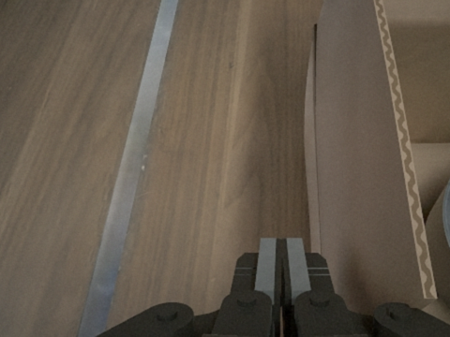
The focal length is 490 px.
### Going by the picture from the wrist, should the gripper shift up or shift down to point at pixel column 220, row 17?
up

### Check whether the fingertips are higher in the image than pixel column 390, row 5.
no

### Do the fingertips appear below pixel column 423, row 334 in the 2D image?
no

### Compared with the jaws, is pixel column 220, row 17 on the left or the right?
left

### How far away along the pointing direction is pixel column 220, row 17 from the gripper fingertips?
37.7 cm

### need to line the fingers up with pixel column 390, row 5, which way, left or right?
right

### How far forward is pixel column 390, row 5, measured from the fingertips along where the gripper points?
16.9 cm

